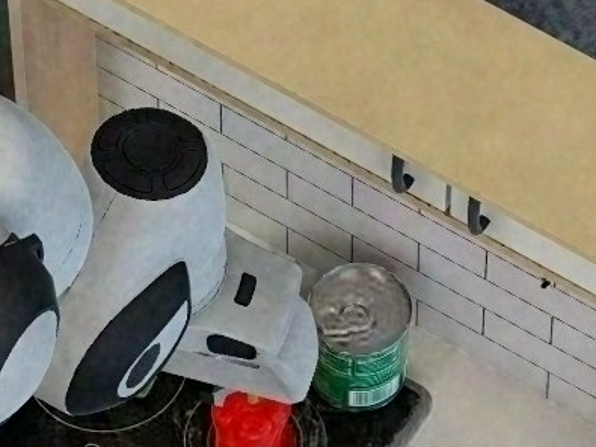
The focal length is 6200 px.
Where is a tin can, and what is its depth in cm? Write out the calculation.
Position in the image: (341, 305)
Edge pixels: (359, 262), (359, 412)
Size in the image = 412 - 262 = 150 px
Actual size ≈ 10.2 cm
Distance from the camera = focal length × actual size / size in the image = 6200 × 10.2 / 150 = 421.6 cm
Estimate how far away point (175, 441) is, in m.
3.971
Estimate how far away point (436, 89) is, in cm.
360.7
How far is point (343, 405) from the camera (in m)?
3.975
